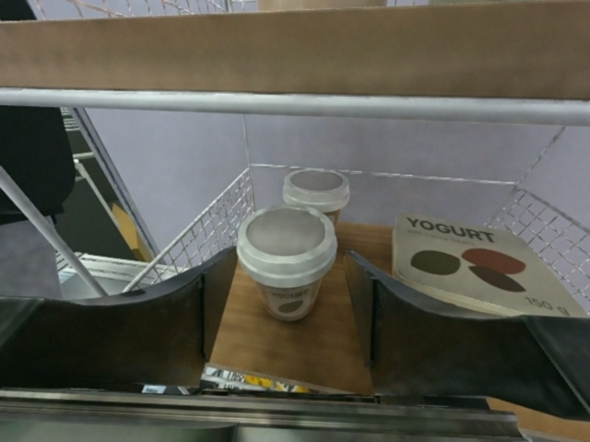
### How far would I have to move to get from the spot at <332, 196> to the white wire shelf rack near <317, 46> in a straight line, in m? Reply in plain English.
The Euclidean distance from the spot at <332, 196> to the white wire shelf rack near <317, 46> measures 0.149 meters.

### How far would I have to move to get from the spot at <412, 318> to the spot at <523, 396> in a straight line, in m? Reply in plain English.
The Euclidean distance from the spot at <412, 318> to the spot at <523, 396> measures 0.032 meters.

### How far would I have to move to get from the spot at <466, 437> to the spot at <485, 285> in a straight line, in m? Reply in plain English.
The Euclidean distance from the spot at <466, 437> to the spot at <485, 285> measures 0.147 meters.

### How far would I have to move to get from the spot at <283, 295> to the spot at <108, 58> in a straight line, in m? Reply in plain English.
The Euclidean distance from the spot at <283, 295> to the spot at <108, 58> measures 0.123 meters.

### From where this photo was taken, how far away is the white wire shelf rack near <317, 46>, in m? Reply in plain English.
The depth of the white wire shelf rack near <317, 46> is 0.029 meters.

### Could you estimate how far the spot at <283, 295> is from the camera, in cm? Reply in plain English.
The spot at <283, 295> sits 12.8 centimeters from the camera.

